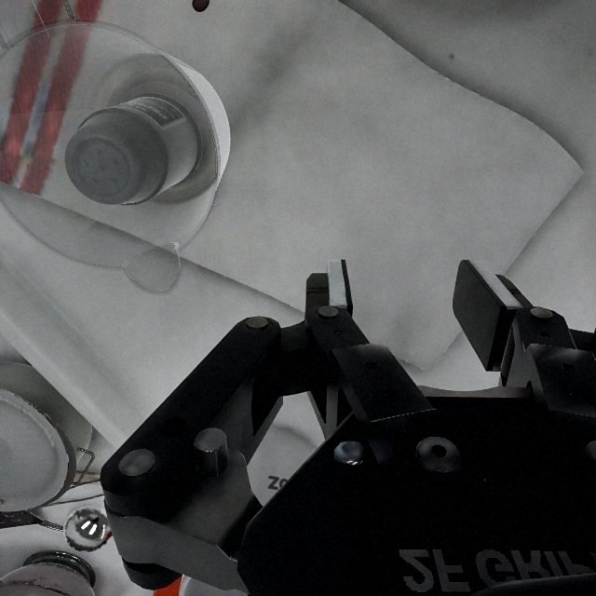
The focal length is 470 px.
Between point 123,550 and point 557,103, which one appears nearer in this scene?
point 123,550

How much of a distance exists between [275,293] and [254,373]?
0.162 m

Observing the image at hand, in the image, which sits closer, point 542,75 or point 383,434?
point 383,434

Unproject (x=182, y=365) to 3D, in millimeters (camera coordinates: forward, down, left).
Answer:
(298, 43, 74)

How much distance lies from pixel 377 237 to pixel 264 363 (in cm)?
16.0

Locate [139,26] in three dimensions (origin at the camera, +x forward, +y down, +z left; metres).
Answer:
(0.210, -0.122, 0.072)

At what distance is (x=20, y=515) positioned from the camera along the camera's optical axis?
0.351m

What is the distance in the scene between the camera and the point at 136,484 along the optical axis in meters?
0.074

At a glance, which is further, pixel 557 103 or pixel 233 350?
pixel 557 103

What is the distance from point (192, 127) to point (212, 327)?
118 mm

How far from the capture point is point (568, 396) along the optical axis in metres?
0.085

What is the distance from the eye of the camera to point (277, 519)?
0.070 meters

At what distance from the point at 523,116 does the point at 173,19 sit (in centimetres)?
17.4

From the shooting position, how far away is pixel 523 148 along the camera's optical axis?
0.763 ft

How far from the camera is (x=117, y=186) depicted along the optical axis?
0.169m

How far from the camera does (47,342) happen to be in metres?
0.270

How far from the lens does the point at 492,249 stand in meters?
0.256
